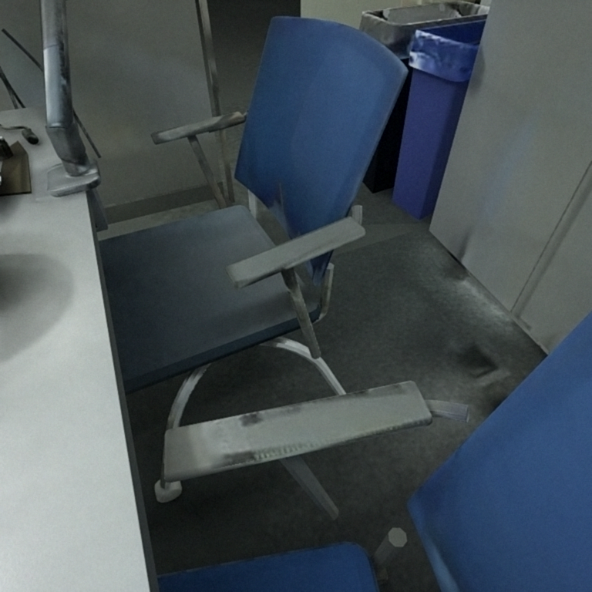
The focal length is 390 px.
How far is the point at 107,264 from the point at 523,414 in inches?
34.12

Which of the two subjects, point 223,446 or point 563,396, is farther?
point 223,446

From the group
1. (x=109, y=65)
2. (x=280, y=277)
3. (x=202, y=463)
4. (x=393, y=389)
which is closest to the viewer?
(x=202, y=463)

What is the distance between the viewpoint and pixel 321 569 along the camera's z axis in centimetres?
48.7

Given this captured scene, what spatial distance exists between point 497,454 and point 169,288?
688 millimetres

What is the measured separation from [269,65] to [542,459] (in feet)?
2.91

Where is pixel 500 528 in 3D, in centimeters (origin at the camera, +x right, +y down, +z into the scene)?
(18.2, 20.6, 34.8)

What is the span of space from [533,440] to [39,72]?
157.5 cm

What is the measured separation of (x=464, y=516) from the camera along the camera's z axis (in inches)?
15.27

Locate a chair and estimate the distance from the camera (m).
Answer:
(324,67), 0.734 m

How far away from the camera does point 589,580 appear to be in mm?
279

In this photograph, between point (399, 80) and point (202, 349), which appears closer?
point (399, 80)

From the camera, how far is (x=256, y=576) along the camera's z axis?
48.1 cm

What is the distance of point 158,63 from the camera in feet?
4.42

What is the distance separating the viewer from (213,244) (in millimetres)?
954

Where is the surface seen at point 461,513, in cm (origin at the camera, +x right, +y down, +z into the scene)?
(16.5, 21.7, 39.2)

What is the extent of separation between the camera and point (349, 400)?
403 mm

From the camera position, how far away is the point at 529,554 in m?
0.32
